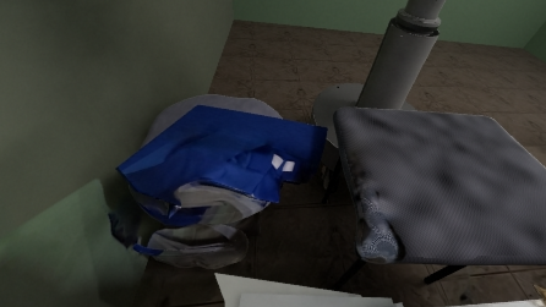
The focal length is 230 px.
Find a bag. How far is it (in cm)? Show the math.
Location: (231, 203)
Endpoints: (138, 205), (265, 207)
Size in pixels = √((265 - 138)² + (207 - 205)²) = 127 px
Physical size ≈ 30.8 cm
Depth = focal length · physical size / size in pixels = 230 · 30.8 / 127 = 55.8 cm
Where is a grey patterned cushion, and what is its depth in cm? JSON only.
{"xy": [397, 188], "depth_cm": 47.2}
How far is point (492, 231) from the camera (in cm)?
44.7
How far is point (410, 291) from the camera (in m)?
0.874
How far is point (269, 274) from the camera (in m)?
0.857
